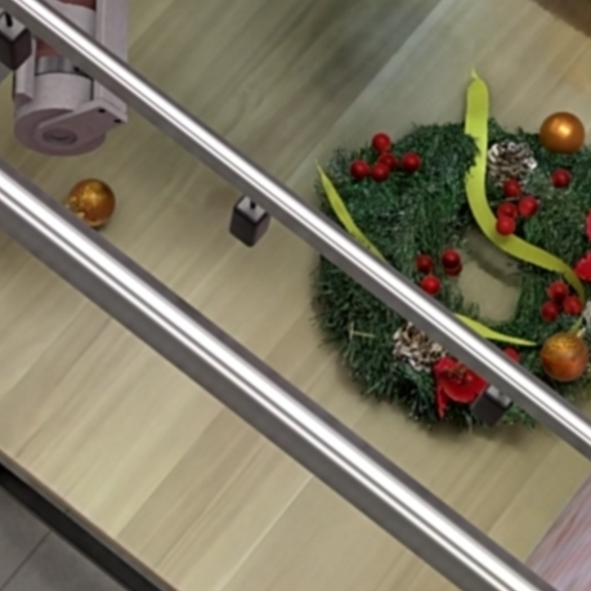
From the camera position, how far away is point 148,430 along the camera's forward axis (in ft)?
5.045

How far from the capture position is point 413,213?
1554 millimetres

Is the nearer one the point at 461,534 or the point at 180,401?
the point at 461,534

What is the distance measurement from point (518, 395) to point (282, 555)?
896 millimetres

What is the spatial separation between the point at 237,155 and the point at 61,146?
705 mm

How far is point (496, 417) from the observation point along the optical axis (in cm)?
68.5

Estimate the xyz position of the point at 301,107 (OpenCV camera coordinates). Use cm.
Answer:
(0.6, -16.4, 164.5)

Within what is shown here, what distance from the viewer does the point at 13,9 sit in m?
0.668

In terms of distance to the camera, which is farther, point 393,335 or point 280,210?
point 393,335

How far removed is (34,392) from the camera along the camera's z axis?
1.538 metres

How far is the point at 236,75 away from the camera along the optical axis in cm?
164.9

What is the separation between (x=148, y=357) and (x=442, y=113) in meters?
0.342

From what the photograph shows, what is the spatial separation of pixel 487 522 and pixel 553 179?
11.43 inches

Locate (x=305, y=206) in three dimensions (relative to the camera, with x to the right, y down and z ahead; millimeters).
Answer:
(4, -31, 654)

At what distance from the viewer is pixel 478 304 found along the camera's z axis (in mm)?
1604

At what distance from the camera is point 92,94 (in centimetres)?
132.3
